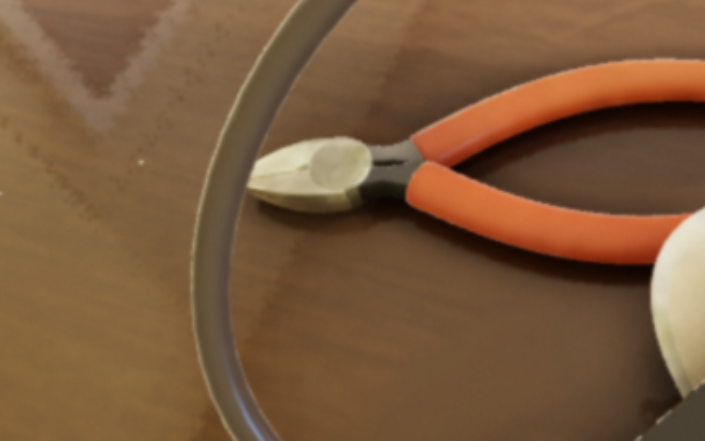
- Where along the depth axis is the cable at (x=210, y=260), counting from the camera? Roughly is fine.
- That's 4in.
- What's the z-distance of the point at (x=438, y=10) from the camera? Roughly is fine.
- Estimated at 9in.
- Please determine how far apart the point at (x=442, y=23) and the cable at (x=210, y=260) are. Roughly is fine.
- Just about 6in.
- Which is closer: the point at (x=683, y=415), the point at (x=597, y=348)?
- The point at (x=683, y=415) is closer to the camera.
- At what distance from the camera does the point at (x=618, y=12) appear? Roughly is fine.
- Somewhere near 8in.
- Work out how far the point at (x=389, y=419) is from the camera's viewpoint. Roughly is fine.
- Its depth is about 6in.
